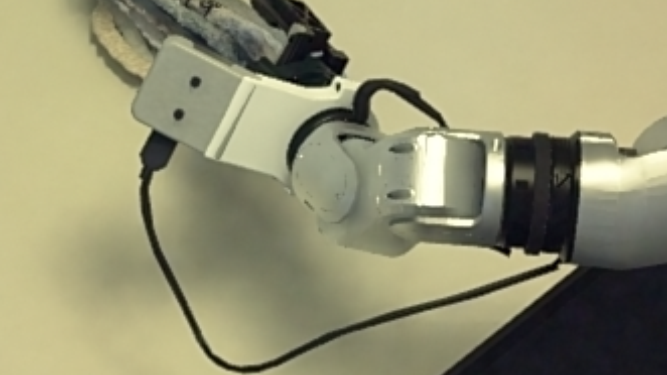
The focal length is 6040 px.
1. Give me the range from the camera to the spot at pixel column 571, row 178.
311 centimeters
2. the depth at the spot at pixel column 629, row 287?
433 centimeters
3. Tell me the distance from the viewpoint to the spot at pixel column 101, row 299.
330 centimeters
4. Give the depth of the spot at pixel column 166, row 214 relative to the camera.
334 centimeters
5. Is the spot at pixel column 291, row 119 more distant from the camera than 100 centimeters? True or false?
True
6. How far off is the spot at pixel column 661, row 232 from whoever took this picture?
312 centimeters
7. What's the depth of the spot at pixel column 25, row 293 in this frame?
330 centimeters
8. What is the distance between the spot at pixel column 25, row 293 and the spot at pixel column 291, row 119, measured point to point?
20 centimeters
